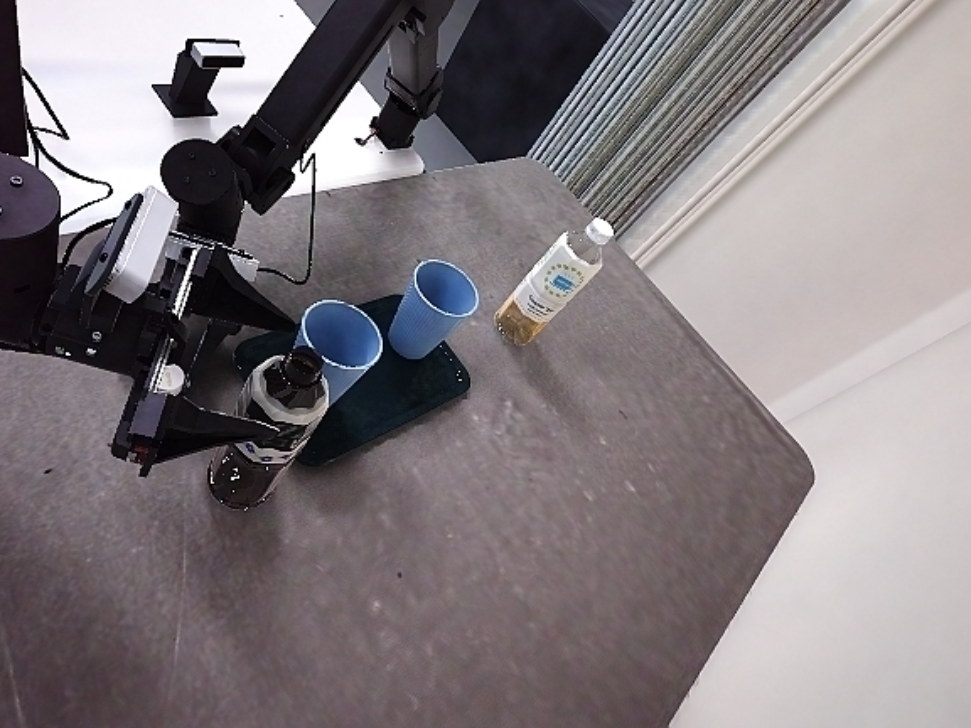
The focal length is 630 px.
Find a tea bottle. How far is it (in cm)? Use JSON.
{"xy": [565, 277], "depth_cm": 77.8}
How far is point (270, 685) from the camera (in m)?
0.506
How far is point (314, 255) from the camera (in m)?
0.804
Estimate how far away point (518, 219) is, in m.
1.076
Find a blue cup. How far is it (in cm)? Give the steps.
Position in the image: (429, 297)
Endpoints: (391, 343), (463, 271)
Size in the image = √((463 − 391)² + (343 − 271)²) = 102 px
Real size ≈ 12.3 cm
Distance = focal length × real size ÷ size in the image = 630 × 12.3 ÷ 102 = 76.0 cm
